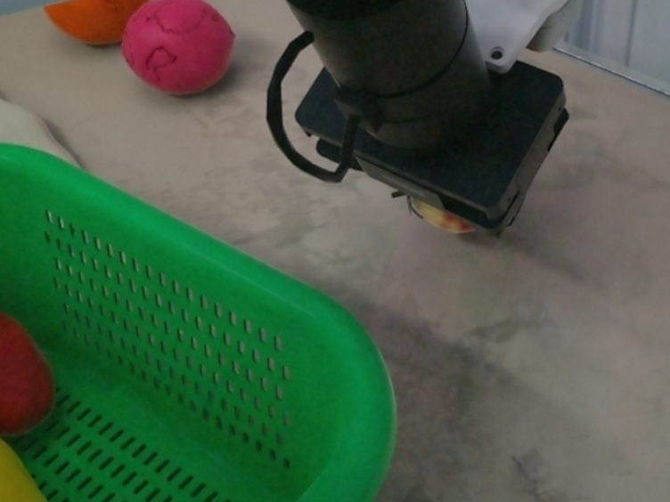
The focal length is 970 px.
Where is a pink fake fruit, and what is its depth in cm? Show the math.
Position in the image: (182, 40)
Opposite edges: (140, 7), (215, 81)
Apparent size = sqrt((215 - 140)^2 + (81 - 7)^2) = 105 px
Actual size: about 6.2 cm
Distance = focal length * actual size / apparent size = 970 * 6.2 / 105 = 57.3 cm
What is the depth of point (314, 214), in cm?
52.9
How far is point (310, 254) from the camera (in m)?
0.507
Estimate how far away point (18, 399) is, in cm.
39.7
